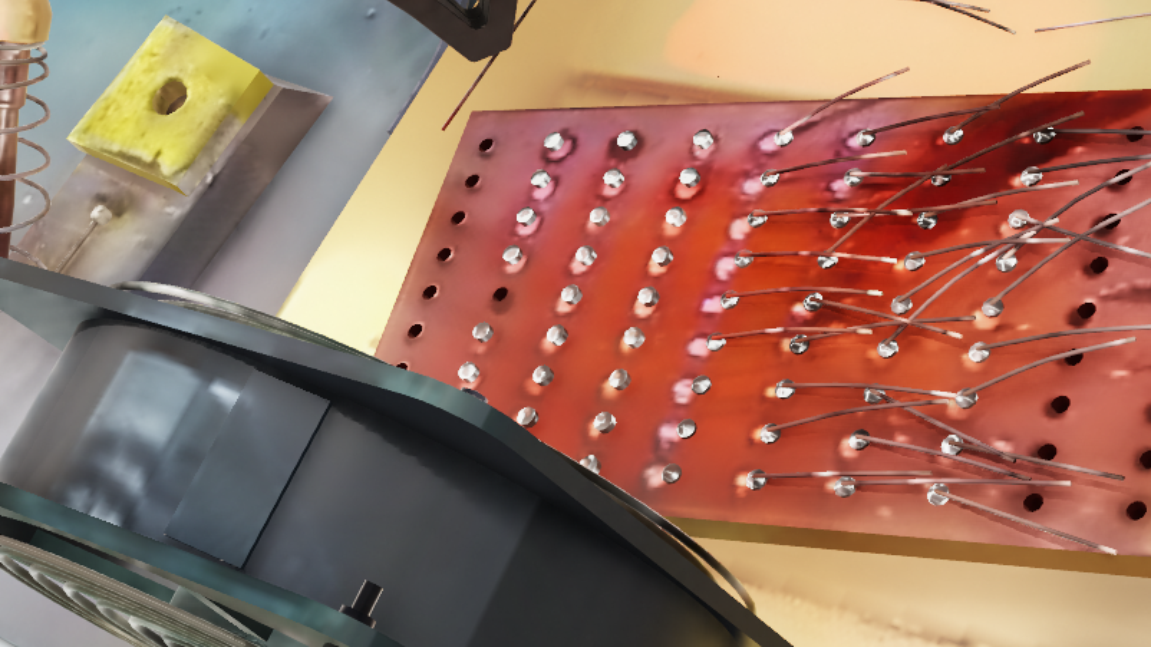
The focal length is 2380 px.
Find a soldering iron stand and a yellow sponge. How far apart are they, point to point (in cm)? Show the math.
Soldering iron stand: at (132, 230), depth ≈ 92.8 cm
Yellow sponge: at (147, 152), depth ≈ 93.6 cm
Offset across the image ≈ 3.1 cm
Depth offset = 93.6 - 92.8 = 0.8 cm
Total distance = √(offset across the image² + depth offset²) = √(3.1² + 0.8²) = 3.2 cm
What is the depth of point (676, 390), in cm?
71.5
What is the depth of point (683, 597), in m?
0.593
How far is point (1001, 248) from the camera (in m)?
0.682
